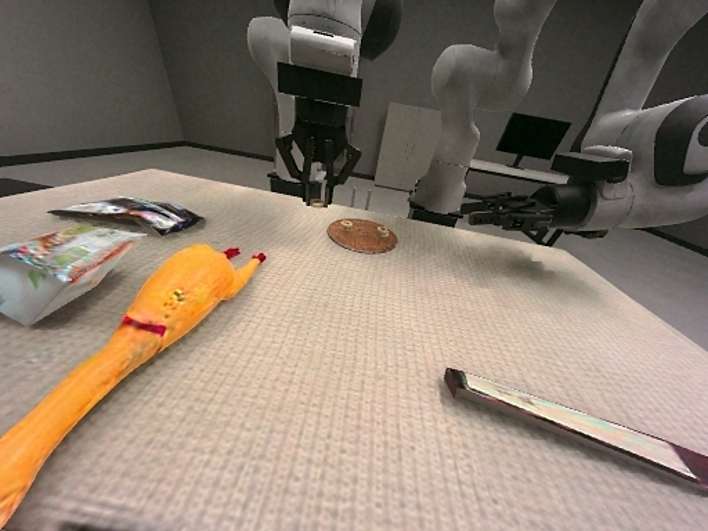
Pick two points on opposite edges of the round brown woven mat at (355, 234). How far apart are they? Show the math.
True size ≈ 15.4 cm
Edges: (327, 229), (398, 243)
Size in pixels = sqrt((398 - 327)^2 + (243 - 229)^2) = 72 px
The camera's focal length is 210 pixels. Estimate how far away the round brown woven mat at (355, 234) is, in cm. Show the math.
Depth = focal length * true size / size in pixels = 210 * 15.4 / 72 = 44.9 cm
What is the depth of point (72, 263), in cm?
19.8
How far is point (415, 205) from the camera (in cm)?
69.3
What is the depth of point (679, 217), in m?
0.32
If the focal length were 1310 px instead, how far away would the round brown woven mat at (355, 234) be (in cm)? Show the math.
Depth = focal length * true size / size in pixels = 1310 * 15.4 / 72 = 280.2 cm
